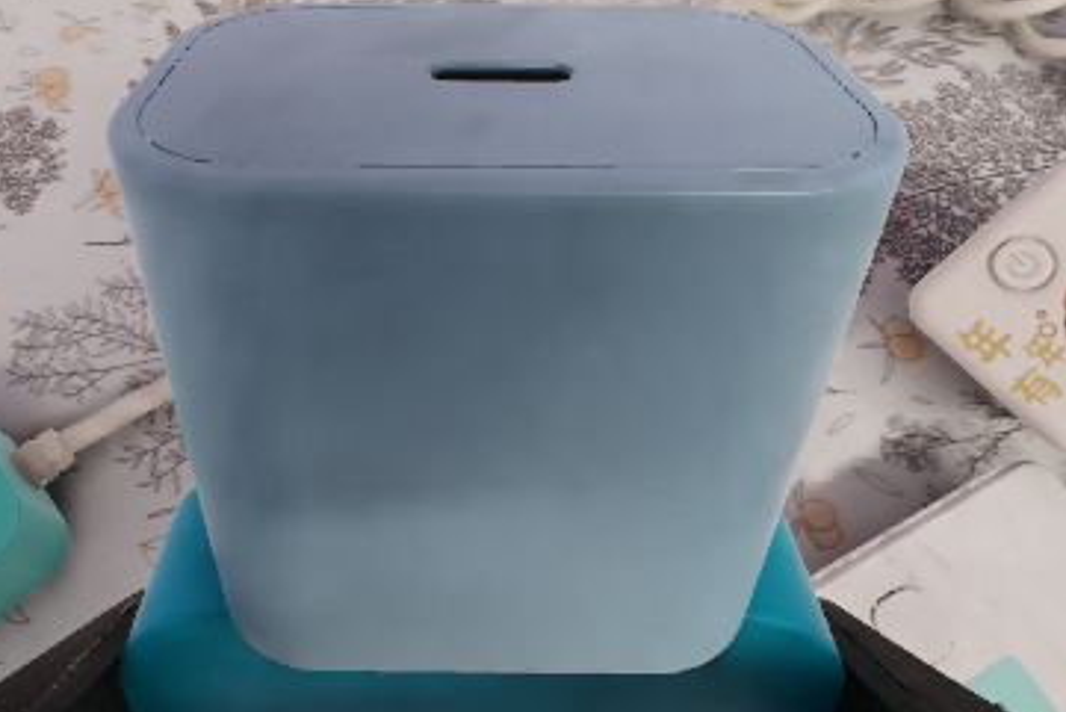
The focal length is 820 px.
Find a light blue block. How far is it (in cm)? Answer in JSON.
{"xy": [332, 226], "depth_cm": 3.8}
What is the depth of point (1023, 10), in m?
0.312
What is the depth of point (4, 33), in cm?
31.9
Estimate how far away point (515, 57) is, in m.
0.050
